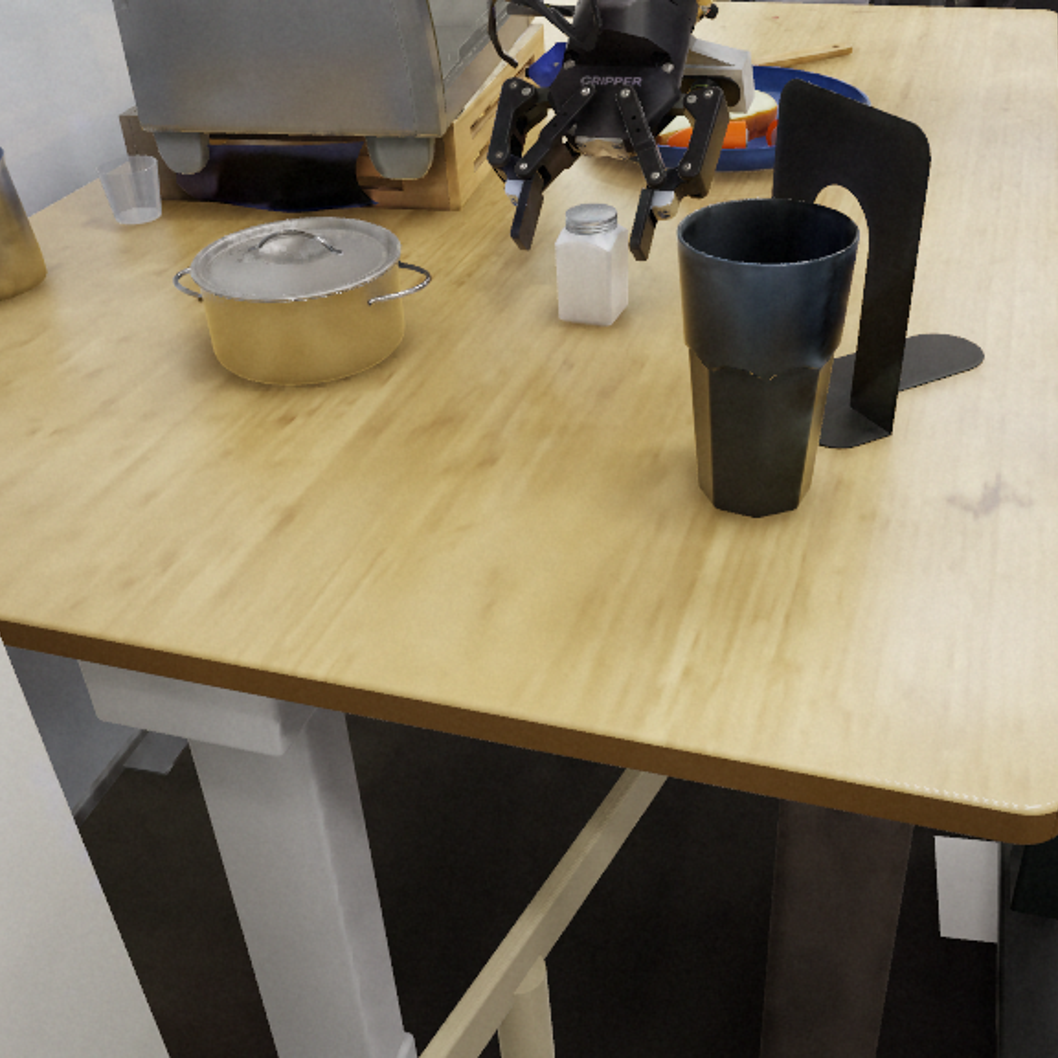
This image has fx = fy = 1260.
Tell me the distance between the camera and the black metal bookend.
0.641 m, roughly.

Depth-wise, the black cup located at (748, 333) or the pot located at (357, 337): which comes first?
I'd say the black cup.

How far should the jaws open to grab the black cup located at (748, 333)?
The black cup located at (748, 333): about 0.065 m.

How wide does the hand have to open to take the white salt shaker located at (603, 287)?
Close to 0.045 m.

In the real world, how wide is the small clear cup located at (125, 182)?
I'd put it at 0.039 m.

